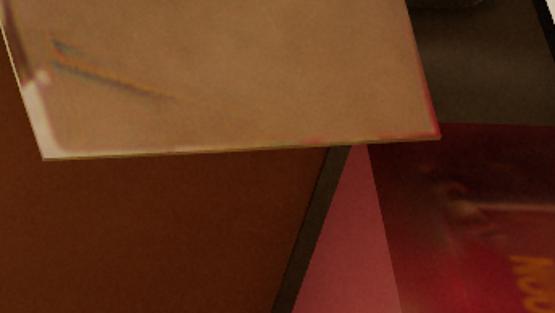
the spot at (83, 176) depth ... 2.13 metres
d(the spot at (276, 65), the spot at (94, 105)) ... 0.10 metres
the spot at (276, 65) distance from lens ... 2.01 metres
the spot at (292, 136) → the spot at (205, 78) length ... 0.05 metres
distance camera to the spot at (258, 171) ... 2.17 metres
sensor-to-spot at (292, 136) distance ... 1.99 metres
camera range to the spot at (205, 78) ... 1.99 metres
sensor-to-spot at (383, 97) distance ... 2.01 metres
